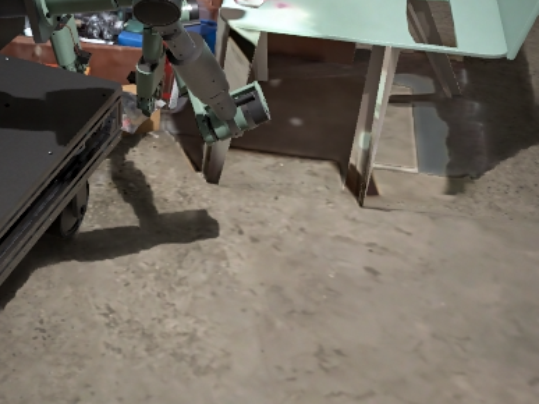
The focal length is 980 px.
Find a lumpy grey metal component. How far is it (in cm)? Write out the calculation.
Pixel: (105, 29)
Endpoints: (81, 25), (123, 25)
Apparent span = 123 - 81 = 42 px
Physical span ≈ 12.0 cm
Distance = focal length * physical span / apparent span = 980 * 12.0 / 42 = 280.0 cm
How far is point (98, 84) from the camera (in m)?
2.024
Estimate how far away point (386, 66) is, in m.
2.115
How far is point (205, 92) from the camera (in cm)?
179.6
